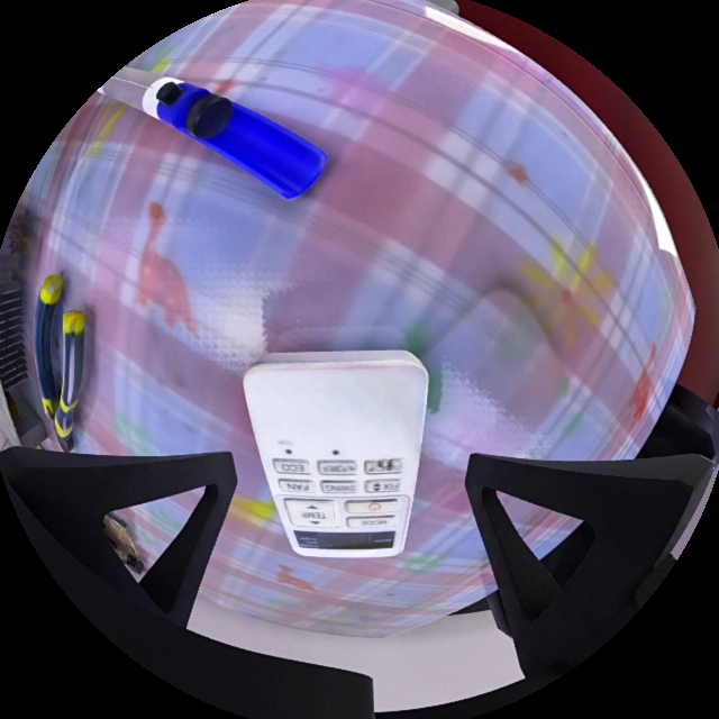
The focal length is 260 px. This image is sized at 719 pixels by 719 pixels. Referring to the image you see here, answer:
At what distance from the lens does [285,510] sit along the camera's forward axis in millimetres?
96

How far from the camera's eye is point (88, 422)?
11.2 centimetres

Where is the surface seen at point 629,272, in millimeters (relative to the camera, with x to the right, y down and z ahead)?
(144, -46, 78)

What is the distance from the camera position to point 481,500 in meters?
0.07

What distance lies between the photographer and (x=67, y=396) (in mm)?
84

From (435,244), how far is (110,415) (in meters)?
0.20

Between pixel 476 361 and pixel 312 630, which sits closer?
pixel 476 361

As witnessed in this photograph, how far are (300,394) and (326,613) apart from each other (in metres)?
0.32

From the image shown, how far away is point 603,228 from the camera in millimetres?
72

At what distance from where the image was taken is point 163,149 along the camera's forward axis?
0.06 metres

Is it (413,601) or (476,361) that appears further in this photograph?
(413,601)

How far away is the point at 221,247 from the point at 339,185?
0.05 meters

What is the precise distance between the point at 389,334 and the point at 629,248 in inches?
5.59

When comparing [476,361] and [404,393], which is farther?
[476,361]

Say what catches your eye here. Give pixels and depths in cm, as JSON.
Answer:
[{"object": "white remote control", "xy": [319, 440], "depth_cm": 8.3}]

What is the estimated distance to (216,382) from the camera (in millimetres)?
101

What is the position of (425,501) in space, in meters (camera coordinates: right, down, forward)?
(0.036, 0.078, 0.125)

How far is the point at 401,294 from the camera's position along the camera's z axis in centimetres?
8.9
